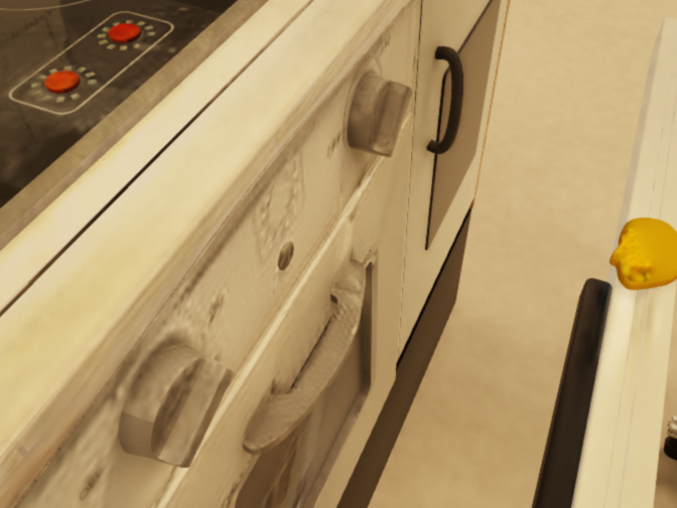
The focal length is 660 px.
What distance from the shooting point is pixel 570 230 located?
112.2 centimetres

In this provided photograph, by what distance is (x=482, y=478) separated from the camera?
841mm

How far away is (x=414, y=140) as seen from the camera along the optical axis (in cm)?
47.0

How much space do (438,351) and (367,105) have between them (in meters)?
0.691

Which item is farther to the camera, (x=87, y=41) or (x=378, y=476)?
(x=378, y=476)

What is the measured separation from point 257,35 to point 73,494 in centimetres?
18.7

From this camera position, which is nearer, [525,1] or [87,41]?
[87,41]

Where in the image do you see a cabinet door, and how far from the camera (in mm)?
(444, 176), 603 mm

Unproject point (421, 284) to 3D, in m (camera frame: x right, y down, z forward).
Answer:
(0.087, 0.032, 0.680)

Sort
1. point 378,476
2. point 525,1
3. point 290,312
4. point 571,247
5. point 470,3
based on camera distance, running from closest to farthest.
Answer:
point 290,312 < point 470,3 < point 378,476 < point 571,247 < point 525,1

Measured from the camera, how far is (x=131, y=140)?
240 millimetres

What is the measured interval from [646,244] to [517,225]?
0.941 metres

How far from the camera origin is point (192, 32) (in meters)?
0.278

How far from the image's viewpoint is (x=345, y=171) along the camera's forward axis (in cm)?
35.5

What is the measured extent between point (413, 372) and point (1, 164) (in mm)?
666

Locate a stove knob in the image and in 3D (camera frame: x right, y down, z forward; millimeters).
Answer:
(391, 102), at (28, -78, 342)

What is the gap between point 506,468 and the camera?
0.848 metres

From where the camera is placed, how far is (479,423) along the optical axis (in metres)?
0.891

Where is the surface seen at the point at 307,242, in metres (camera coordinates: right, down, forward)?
(-0.015, -0.006, 0.336)
